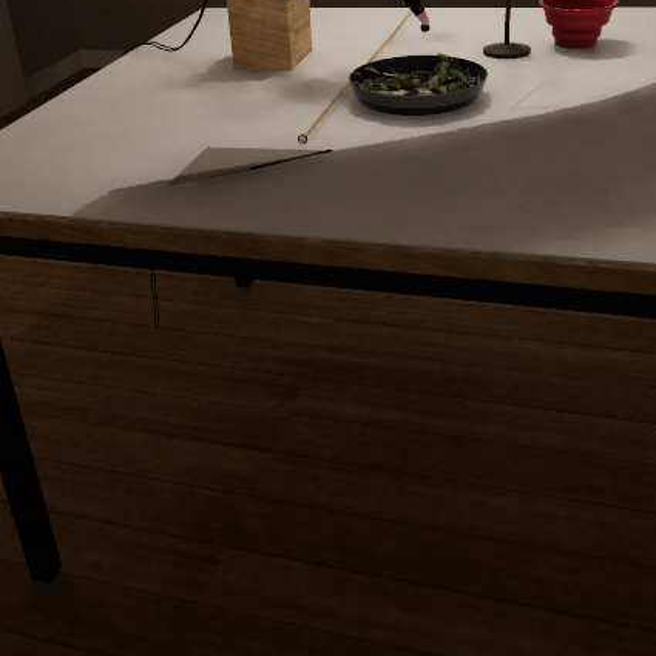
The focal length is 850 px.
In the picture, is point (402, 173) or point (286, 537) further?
point (286, 537)

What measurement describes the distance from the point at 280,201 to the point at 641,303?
1.401 ft

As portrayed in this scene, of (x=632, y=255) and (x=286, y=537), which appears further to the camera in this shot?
(x=286, y=537)

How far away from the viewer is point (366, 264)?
37.19 inches

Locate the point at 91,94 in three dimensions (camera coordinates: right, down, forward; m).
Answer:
(-0.412, -0.406, 1.442)

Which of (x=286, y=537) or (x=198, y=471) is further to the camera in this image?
(x=198, y=471)

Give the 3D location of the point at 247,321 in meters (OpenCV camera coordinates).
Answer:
(-0.204, -0.018, 2.176)

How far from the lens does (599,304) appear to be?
953mm

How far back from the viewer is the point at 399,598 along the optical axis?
1.47 meters

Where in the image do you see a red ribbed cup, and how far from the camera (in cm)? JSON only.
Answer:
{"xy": [562, 14], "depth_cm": 145.4}

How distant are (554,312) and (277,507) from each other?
2.959ft

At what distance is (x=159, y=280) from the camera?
7.795 feet

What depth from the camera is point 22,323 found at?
222.4cm

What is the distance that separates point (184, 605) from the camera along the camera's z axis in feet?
4.83

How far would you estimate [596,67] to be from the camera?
4.629 feet

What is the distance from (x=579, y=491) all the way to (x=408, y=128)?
80.3 centimetres

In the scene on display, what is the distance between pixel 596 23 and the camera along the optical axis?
1.46 meters

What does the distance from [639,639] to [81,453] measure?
3.567 feet
